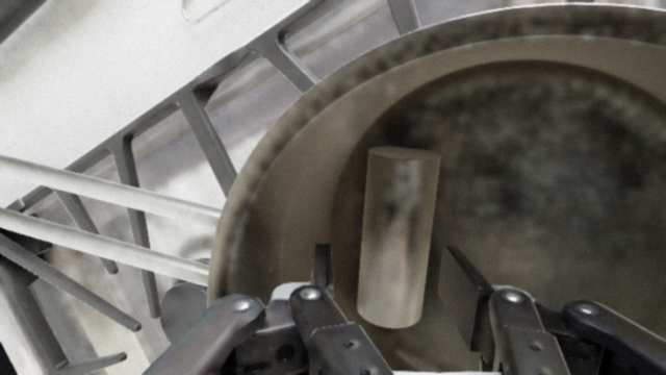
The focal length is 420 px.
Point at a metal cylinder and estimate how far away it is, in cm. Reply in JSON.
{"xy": [400, 243], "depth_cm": 18.0}
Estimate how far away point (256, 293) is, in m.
0.15
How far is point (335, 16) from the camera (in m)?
0.24
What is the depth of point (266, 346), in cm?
11.2
